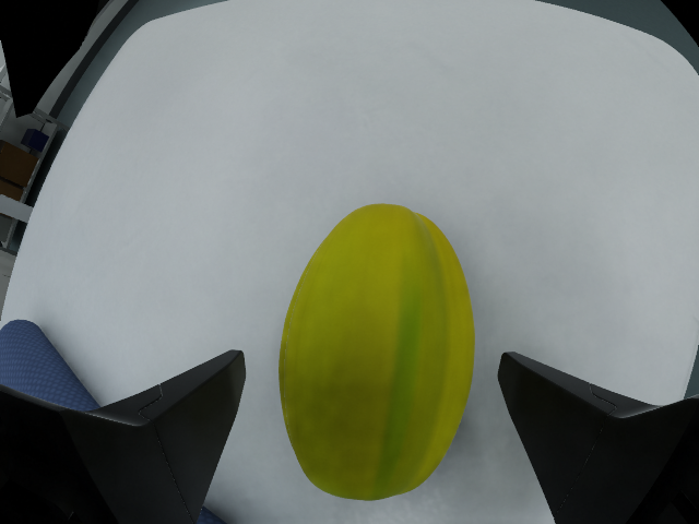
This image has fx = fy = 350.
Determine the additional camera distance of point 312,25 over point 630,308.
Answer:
4.0 in.
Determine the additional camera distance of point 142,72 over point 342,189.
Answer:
4.4 in.
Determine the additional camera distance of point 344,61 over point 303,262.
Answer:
1.0 in.
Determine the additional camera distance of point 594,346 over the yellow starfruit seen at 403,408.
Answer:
1.5 in.
